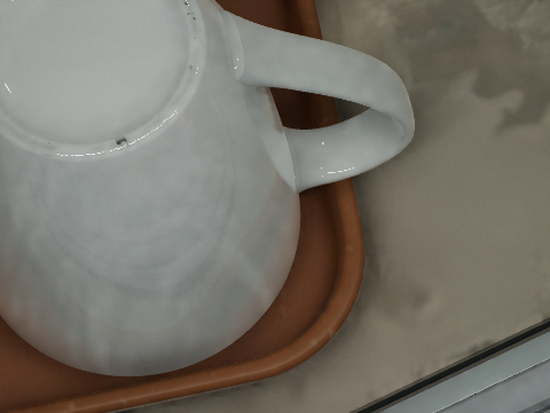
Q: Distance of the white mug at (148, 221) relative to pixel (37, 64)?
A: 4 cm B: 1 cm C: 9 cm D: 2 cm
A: A
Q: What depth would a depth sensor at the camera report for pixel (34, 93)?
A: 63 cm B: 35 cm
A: A
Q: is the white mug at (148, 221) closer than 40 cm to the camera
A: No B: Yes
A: A
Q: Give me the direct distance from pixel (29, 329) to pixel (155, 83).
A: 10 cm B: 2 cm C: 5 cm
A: A
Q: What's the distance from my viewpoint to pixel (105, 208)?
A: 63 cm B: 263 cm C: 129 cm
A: A
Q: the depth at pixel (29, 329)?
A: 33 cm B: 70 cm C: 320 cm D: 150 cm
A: B
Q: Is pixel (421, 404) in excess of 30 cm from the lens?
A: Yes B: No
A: A
